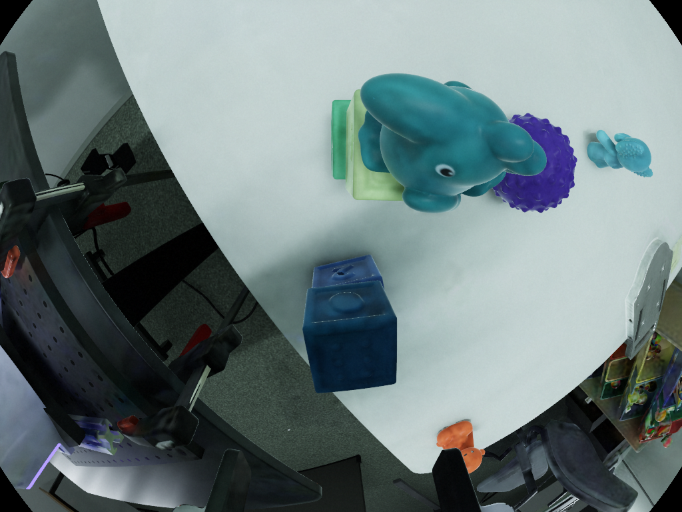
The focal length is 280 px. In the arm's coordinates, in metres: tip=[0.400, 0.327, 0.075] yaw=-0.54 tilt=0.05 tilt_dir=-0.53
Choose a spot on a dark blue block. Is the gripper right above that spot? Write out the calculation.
Dark blue block: at (335, 326)
Spot straight below the gripper: (335, 351)
Gap right in the image ~ -0.001 m
Gap up in the image ~ 0.018 m
Image right, in the arm's axes = (cos(yaw), sin(yaw)) = (cos(-0.54), sin(-0.54)) = (0.858, -0.514)
Image up, in the arm's axes = (-sin(yaw), cos(yaw)) = (0.514, 0.858)
Move = gap right * image right + gap up * image up = -0.001 * (0.858, -0.514) + 0.018 * (0.514, 0.858) = (0.008, 0.016) m
Target = tip + move = (0.400, 0.327) + (0.008, 0.016) = (0.408, 0.343) m
Distance to move = sqrt(0.008**2 + 0.016**2) = 0.018 m
Lined up (within 0.02 m)? 0.018 < 0.02, so yes
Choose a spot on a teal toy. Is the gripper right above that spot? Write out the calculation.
Teal toy: at (401, 131)
Spot straight below the gripper: (335, 351)
Gap right in the image ~ 0.016 m
Gap up in the image ~ 0.113 m
Image right, in the arm's axes = (cos(yaw), sin(yaw)) = (cos(-0.54), sin(-0.54)) = (0.858, -0.514)
Image up, in the arm's axes = (-sin(yaw), cos(yaw)) = (0.514, 0.858)
Move = gap right * image right + gap up * image up = 0.016 * (0.858, -0.514) + 0.113 * (0.514, 0.858) = (0.072, 0.089) m
Target = tip + move = (0.400, 0.327) + (0.072, 0.089) = (0.472, 0.416) m
Distance to move = sqrt(0.072**2 + 0.089**2) = 0.114 m
Lined up (within 0.02 m)? 0.114 >= 0.02, so no
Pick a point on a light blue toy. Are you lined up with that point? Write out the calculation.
Light blue toy: at (636, 154)
Spot straight below the gripper: (335, 351)
Gap right in the image ~ 0.305 m
Gap up in the image ~ 0.153 m
Image right, in the arm's axes = (cos(yaw), sin(yaw)) = (cos(-0.54), sin(-0.54)) = (0.858, -0.514)
Image up, in the arm's axes = (-sin(yaw), cos(yaw)) = (0.514, 0.858)
Move = gap right * image right + gap up * image up = 0.305 * (0.858, -0.514) + 0.153 * (0.514, 0.858) = (0.340, -0.025) m
Target = tip + move = (0.400, 0.327) + (0.340, -0.025) = (0.740, 0.302) m
Distance to move = sqrt(0.340**2 + (-0.025)**2) = 0.341 m
Lined up (within 0.02 m)? 0.341 >= 0.02, so no
